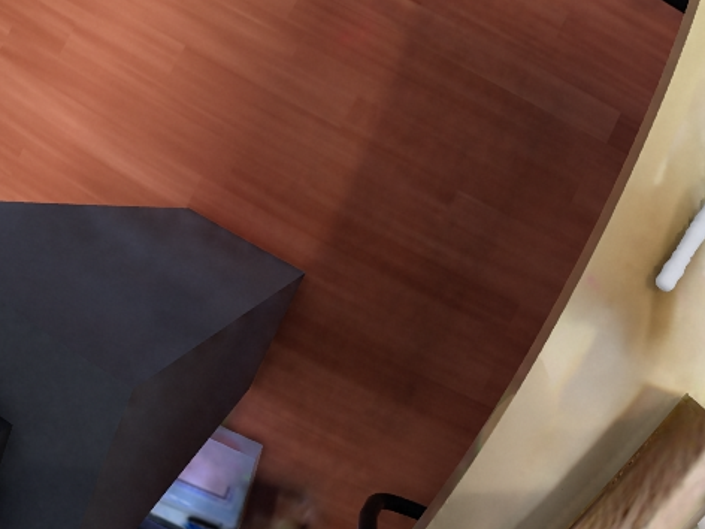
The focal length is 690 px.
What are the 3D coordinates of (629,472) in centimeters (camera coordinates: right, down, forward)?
(9.1, 7.4, 21.4)

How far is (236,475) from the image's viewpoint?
2.230 feet

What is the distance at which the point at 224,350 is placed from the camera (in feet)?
1.343

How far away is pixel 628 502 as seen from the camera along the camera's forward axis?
0.654ft

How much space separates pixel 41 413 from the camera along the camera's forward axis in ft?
0.774

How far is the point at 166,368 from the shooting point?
27.1 centimetres

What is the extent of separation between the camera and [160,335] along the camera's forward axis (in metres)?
0.300

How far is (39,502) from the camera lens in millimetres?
239

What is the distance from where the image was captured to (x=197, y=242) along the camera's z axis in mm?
555

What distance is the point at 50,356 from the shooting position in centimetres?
23.4
